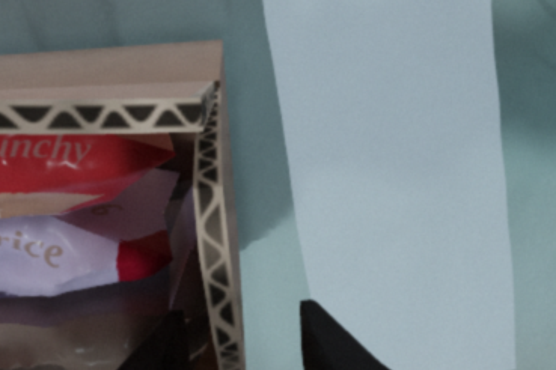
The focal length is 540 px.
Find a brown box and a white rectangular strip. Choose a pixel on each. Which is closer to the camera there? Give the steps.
Brown box: pixel (198, 107), depth ≈ 5.7 cm
White rectangular strip: pixel (401, 191), depth ≈ 26.6 cm
Comparison: 5.7 < 26.6
Closer to the camera: brown box
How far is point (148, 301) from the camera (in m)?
0.164
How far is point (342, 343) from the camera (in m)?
0.084
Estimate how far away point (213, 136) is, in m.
0.078
